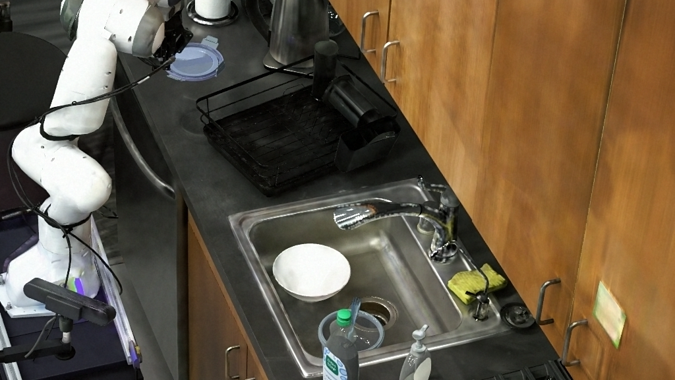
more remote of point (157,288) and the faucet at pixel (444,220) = point (157,288)
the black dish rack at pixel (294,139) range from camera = 4.46 m
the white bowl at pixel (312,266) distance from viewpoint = 4.27 m
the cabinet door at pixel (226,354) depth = 4.21 m
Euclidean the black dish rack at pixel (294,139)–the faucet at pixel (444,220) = 0.54 m
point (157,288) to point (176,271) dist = 0.26 m
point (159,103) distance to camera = 4.57 m
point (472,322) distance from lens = 4.01 m
